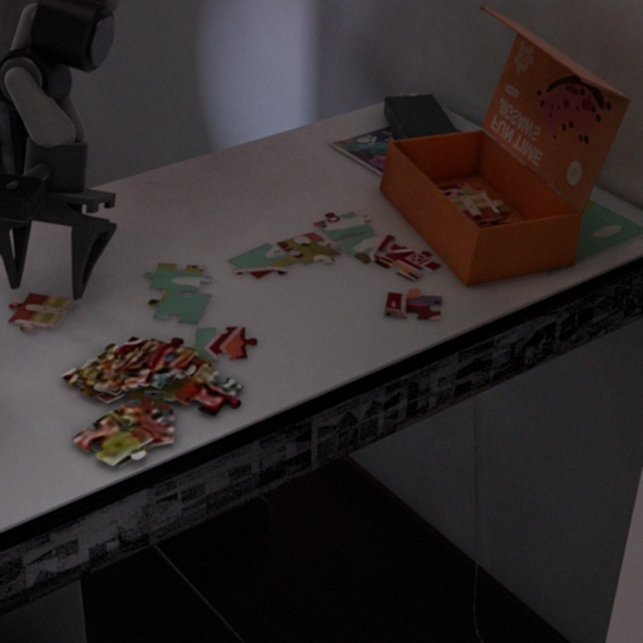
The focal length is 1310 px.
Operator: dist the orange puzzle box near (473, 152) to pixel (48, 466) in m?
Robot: Estimated: 0.66 m.
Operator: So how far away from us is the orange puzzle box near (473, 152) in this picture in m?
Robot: Depth: 1.48 m.
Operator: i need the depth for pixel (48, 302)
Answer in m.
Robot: 1.25 m.
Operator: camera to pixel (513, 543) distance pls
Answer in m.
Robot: 1.84 m, roughly.
